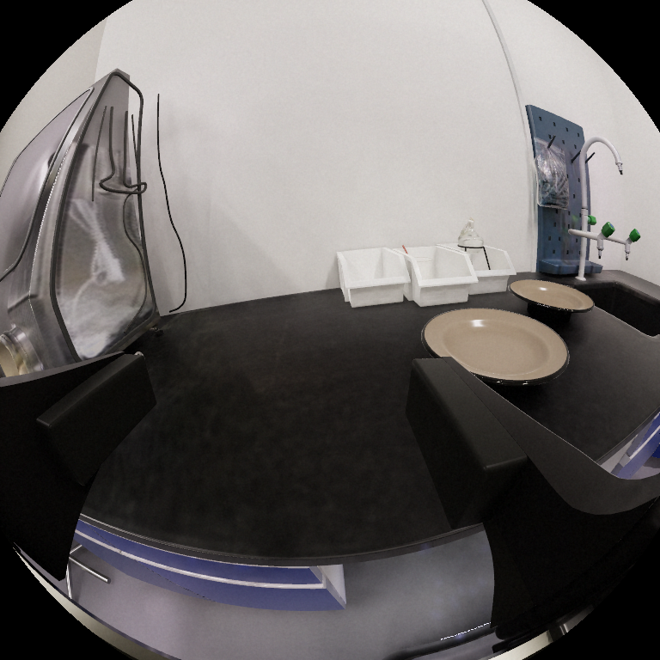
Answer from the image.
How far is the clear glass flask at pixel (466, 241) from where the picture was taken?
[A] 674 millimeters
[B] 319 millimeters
A
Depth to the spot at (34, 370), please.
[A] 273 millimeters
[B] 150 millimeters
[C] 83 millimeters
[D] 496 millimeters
A
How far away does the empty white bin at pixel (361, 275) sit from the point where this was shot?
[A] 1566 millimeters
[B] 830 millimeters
B
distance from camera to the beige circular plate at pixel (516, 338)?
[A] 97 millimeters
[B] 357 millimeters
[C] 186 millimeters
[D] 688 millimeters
B
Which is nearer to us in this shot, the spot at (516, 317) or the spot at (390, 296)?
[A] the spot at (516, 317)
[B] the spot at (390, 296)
A
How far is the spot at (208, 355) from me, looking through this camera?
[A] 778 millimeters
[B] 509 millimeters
B
